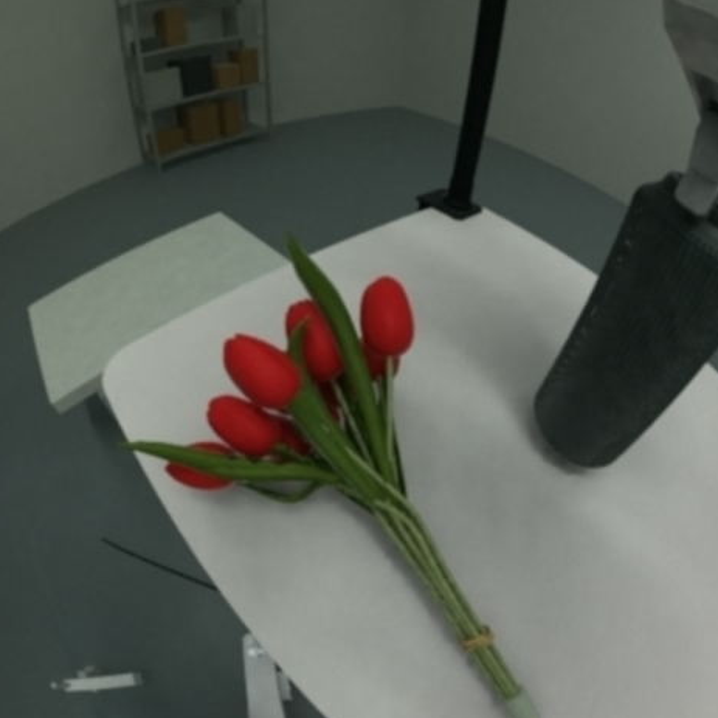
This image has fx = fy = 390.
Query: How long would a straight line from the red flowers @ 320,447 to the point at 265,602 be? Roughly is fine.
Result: about 11 cm
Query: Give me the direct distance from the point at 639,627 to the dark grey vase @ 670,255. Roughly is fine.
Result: about 27 cm
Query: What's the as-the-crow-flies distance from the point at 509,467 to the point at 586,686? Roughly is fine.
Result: about 19 cm
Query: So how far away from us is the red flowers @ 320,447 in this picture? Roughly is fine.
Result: about 21 cm
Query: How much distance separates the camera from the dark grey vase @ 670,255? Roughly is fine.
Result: about 15 cm
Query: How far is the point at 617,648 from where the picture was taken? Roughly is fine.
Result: about 19 cm
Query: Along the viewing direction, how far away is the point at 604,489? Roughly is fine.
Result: about 28 cm
